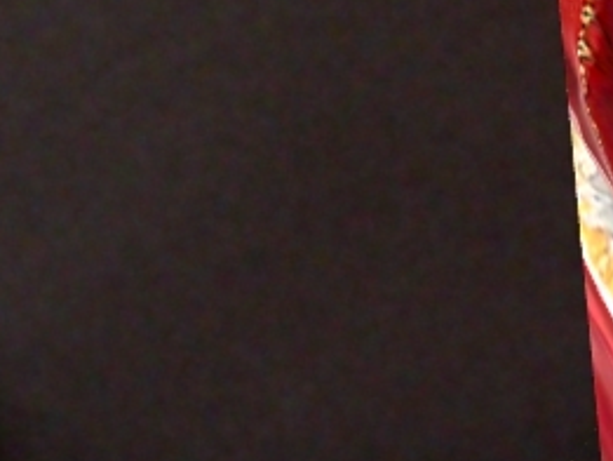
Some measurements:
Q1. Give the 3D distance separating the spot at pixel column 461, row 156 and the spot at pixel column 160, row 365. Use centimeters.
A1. Close to 5.2 centimeters.

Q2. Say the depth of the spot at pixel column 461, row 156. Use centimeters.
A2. Maybe 23.3 centimeters.

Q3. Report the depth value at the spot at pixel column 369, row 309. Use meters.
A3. I'd estimate 0.226 meters.

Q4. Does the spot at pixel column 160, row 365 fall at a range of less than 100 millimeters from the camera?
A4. no

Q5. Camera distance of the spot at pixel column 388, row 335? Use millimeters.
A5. About 225 millimeters from the camera.

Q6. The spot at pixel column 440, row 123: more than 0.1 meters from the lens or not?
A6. yes

